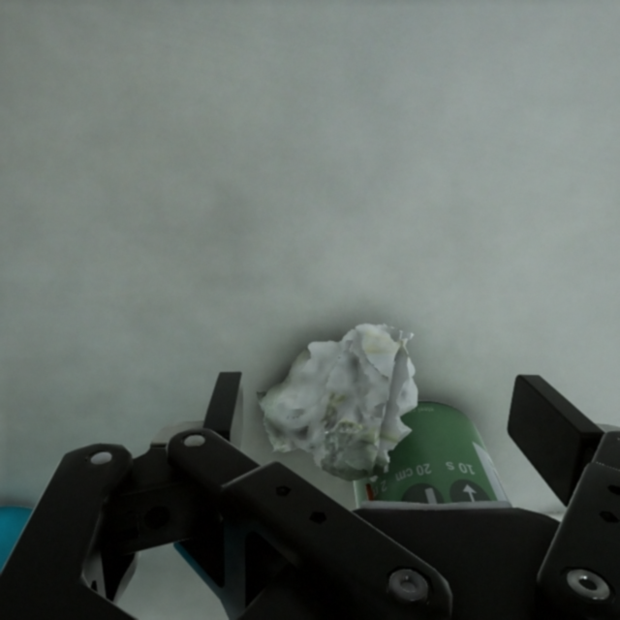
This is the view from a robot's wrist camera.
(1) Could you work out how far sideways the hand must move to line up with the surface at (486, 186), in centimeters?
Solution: right by 4.8
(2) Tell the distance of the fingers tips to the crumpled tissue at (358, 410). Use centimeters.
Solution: 2.8
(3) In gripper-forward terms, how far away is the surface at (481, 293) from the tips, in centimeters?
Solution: 4.7
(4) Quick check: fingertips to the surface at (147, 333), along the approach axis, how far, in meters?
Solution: 0.053
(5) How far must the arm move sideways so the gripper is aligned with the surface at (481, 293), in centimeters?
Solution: right by 5.4
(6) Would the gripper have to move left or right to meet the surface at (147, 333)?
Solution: left
